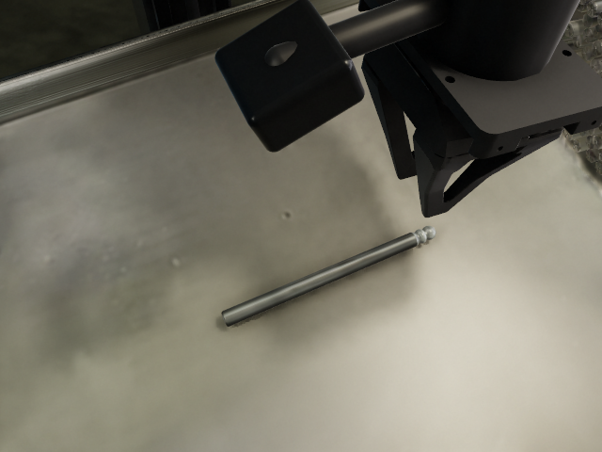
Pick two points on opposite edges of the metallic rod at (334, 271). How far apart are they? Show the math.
Real size ≈ 14.1 cm
Edge pixels: (224, 319), (435, 228)
Apparent size = √((435 - 224)² + (319 - 228)²) = 230 px
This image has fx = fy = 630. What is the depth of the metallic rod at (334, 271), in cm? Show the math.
Distance from the camera = focal length · real size / apparent size = 630 · 14.1 / 230 = 38.6 cm
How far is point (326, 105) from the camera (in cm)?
22.2
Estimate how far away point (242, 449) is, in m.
0.34
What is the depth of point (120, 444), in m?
0.34
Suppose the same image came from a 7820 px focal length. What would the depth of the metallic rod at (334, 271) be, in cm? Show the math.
Distance from the camera = focal length · real size / apparent size = 7820 · 14.1 / 230 = 479.4 cm
